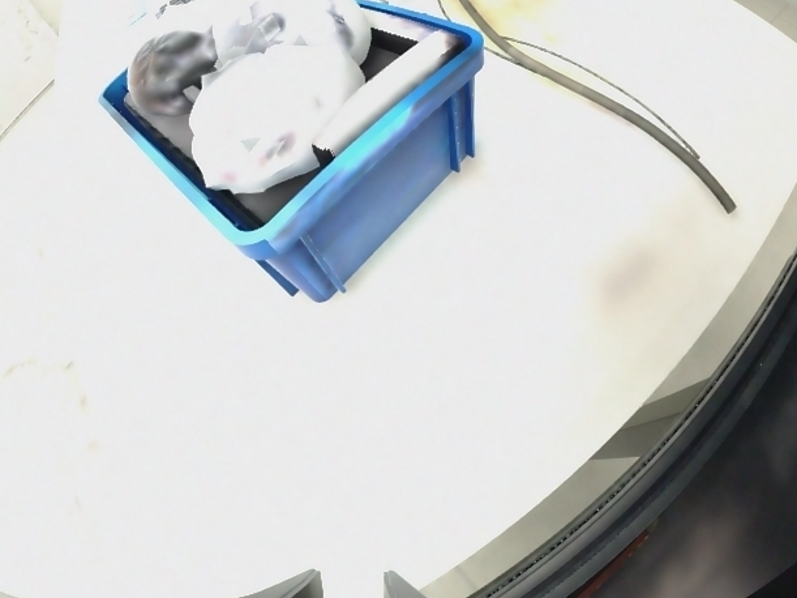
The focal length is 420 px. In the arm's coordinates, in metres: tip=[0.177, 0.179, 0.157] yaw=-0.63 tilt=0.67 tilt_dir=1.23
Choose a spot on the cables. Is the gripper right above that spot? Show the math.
Cables: pixel (707, 178)
Spot straight below the gripper: (411, 525)
Gap right in the picture ≈ 0.209 m
Gap up in the picture ≈ 0.187 m
Picture right, in the arm's axes = (cos(yaw), sin(yaw)) = (cos(-0.63), sin(-0.63)) = (0.808, -0.589)
Picture up, in the arm's axes = (-sin(yaw), cos(yaw)) = (0.589, 0.808)
Move = gap right · picture right + gap up · picture up = 0.209 · (0.808, -0.589) + 0.187 · (0.589, 0.808) = (0.279, 0.028) m
New position = tip + move = (0.177, 0.179) + (0.279, 0.028) = (0.456, 0.207) m
Distance to move = √(0.279² + 0.028²) = 0.280 m
Lined up (within 0.02 m)? 0.280 ≥ 0.02, so no
